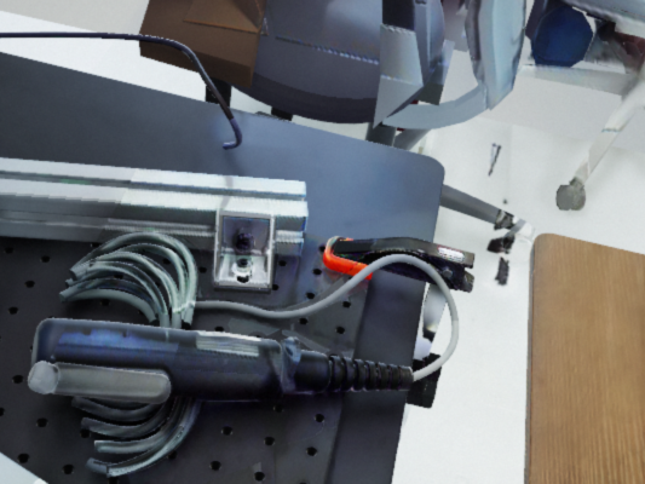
Depth to the cable at (x=214, y=90), please.
Options: 282.3 cm | 71.8 cm | 36.2 cm | 142.3 cm
Answer:
71.8 cm
Estimate the true distance between point (x=635, y=238) and the cable at (x=214, y=90).
Options: 301.7 cm | 148.5 cm | 211.7 cm
Answer:
148.5 cm
I'd like to know which is nearer the camera: point (x=161, y=466) or point (x=635, y=238).
Options: point (x=635, y=238) | point (x=161, y=466)
Answer:
point (x=161, y=466)
what is distance of point (x=153, y=226) to the camera
Options: 181.0 cm | 66.5 cm | 109.7 cm | 40.3 cm
Answer:
66.5 cm
